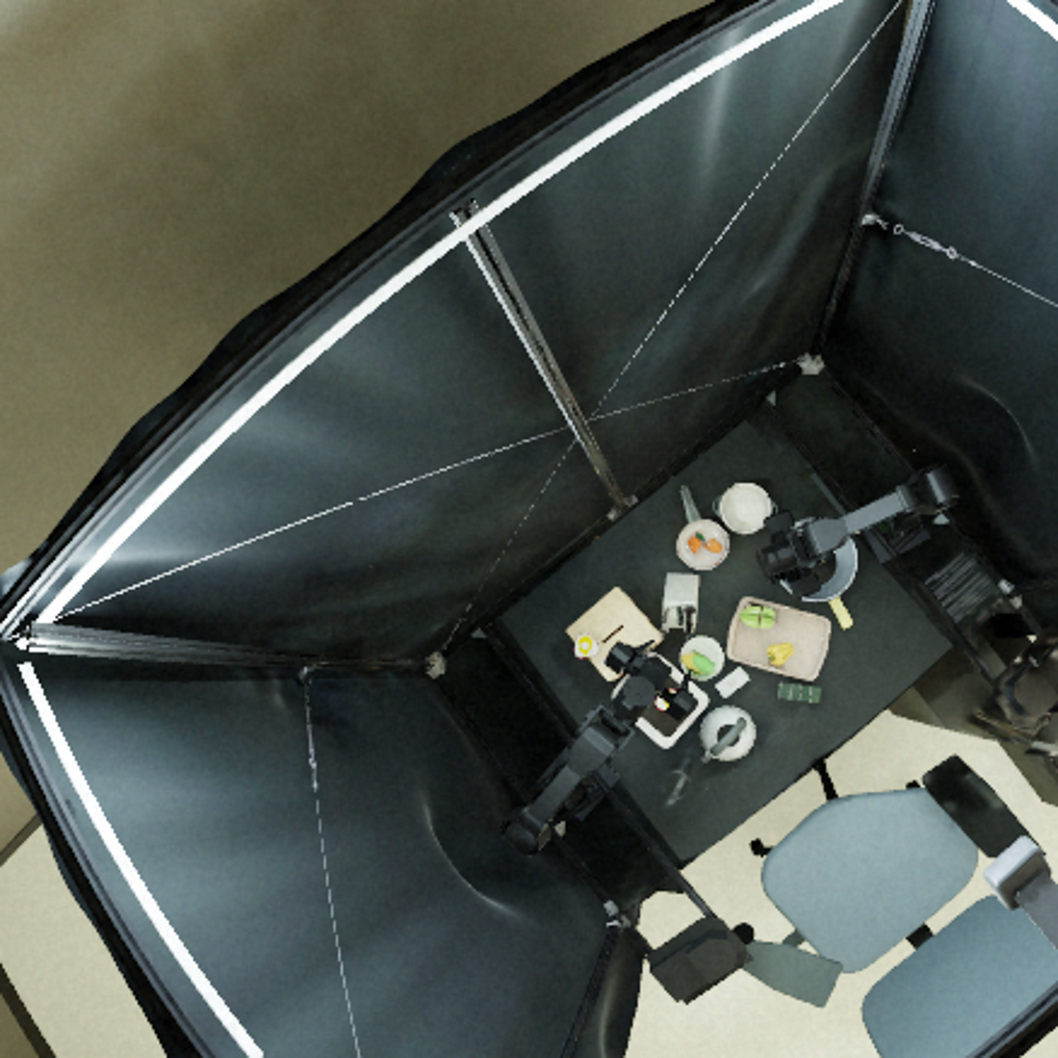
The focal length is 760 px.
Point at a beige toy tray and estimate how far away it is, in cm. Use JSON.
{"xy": [810, 641], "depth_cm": 169.7}
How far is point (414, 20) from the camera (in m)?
1.137
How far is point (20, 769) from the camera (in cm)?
50.3
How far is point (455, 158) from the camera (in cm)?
56.4
